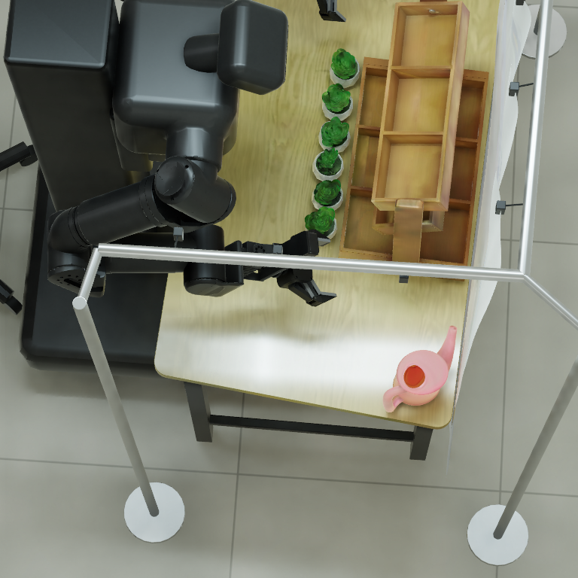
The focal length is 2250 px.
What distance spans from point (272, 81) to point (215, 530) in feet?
5.099

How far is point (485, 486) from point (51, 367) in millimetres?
1021

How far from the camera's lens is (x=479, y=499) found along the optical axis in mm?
5133

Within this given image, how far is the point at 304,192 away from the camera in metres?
4.559

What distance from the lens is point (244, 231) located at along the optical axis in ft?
14.886

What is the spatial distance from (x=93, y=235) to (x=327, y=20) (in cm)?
76.0

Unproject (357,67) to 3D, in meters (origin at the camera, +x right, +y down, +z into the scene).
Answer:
(0.140, -0.451, 4.588)

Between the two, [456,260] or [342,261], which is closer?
[342,261]

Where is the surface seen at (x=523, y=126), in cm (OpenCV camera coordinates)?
(55.9, -38.9, 538.0)

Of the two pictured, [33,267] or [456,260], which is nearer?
[456,260]

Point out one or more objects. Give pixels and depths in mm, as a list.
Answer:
- pink watering can (430,373): 4333 mm
- brown wooden divider rack (390,159): 4217 mm
- green succulent (333,104): 4553 mm

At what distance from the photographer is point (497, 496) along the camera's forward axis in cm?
513.5

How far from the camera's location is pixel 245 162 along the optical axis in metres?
4.577

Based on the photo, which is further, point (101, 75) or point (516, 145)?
point (516, 145)

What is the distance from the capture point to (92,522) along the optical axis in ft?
16.813

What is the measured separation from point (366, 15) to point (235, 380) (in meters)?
0.820

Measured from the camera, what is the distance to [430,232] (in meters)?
4.528

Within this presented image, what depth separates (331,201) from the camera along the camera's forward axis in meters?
4.494
